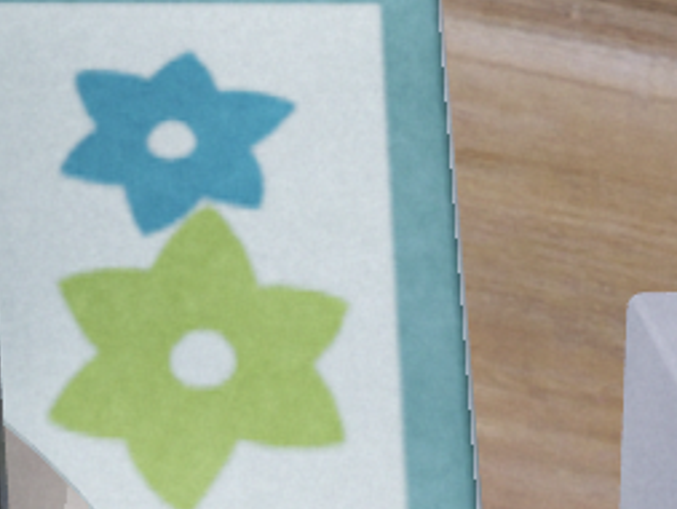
Input: How far does point (464, 54) lie from the point of view of this shot (cm)? Reply in plain English.
Output: Point (464, 54) sits 49.5 centimeters from the camera.
Input: nearer the camera? point (496, 330) or point (239, 392)
Reply in plain English.
Output: When point (496, 330) and point (239, 392) are compared by distance to the camera, the closer is point (239, 392).
Input: How much distance separates the camera from point (491, 119) (cm)? Reply in plain English.
Output: Point (491, 119) sits 48.2 centimeters from the camera.
Input: I'd like the distance from the camera to point (86, 255). Answer in cm. Reply in plain English.
Output: Judging by eye, point (86, 255) is 10.1 centimeters from the camera.
Input: In this picture, how far from the camera is point (86, 95) (cm)? Reply in plain English.
Output: Point (86, 95) lies at roughly 10.8 centimeters from the camera.
Input: Could you work out the distance between point (579, 191) and point (239, 392) (cm)? Reply in plain English.
Output: Taking depth into account, point (579, 191) and point (239, 392) are 37.8 centimeters apart.
Input: What's the camera's distance to point (579, 191) (cm)? Reply in plain English.
Output: The distance from the camera to point (579, 191) comes out to 46.9 centimeters.
